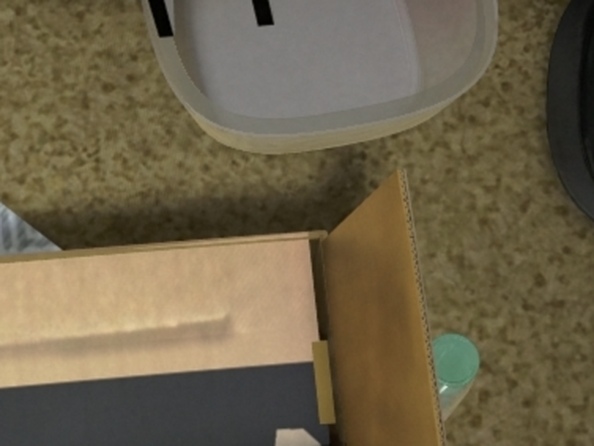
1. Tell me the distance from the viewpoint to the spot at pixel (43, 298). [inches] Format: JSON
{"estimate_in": 23.9}
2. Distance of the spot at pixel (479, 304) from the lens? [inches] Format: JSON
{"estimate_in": 34.6}
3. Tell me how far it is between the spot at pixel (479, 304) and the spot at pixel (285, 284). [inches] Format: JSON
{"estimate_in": 11.1}
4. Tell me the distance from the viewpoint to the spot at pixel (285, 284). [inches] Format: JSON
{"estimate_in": 24.3}
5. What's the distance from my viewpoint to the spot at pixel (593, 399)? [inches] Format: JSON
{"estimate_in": 34.2}
